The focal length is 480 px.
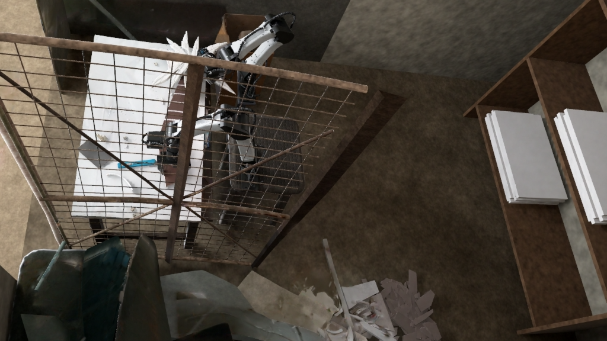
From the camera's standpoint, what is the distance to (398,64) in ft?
10.669

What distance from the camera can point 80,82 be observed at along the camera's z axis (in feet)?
8.658

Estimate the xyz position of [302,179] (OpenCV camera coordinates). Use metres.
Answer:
(-0.004, 0.041, 2.158)

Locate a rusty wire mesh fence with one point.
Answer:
(373, 113)

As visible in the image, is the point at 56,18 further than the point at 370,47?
No

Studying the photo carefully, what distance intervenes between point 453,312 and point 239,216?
1.289 metres

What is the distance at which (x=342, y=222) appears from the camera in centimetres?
271.4

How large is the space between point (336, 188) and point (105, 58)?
1392 mm

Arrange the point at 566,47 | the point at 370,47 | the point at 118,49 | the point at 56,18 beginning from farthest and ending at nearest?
the point at 370,47 → the point at 566,47 → the point at 56,18 → the point at 118,49

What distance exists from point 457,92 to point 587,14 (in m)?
1.041

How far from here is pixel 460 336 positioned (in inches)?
103.17

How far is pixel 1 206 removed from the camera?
2.446 m

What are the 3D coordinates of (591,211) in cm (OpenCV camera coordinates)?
(137.2, 19.6, 230.3)

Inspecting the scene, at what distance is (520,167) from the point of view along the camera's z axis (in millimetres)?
2878

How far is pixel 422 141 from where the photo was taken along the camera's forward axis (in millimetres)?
3122

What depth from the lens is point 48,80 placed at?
280.1 centimetres

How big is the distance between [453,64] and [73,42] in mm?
2808

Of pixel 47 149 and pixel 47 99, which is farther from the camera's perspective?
pixel 47 99
